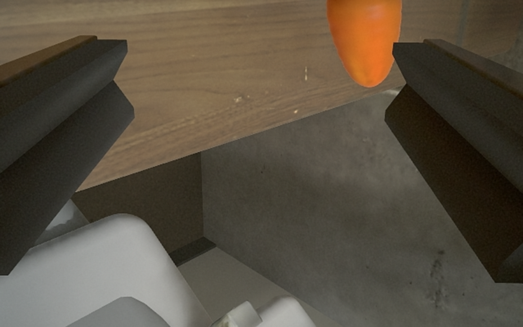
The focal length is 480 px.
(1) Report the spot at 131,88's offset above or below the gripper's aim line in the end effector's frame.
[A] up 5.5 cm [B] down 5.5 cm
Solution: [B]
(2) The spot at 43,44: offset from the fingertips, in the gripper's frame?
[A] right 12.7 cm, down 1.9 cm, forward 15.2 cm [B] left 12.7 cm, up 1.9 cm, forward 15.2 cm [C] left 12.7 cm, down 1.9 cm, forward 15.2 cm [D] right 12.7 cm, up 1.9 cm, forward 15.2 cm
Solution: [C]
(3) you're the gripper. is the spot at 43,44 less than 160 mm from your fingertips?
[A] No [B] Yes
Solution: [A]
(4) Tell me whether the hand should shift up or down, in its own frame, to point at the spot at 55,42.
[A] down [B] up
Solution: [A]
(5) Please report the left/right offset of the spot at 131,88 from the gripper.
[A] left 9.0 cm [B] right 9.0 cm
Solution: [A]
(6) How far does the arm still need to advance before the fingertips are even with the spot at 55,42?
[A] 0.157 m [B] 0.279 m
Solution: [A]
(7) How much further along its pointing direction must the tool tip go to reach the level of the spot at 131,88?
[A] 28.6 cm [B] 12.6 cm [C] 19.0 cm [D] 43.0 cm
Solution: [C]
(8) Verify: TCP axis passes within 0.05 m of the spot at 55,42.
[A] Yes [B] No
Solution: [B]
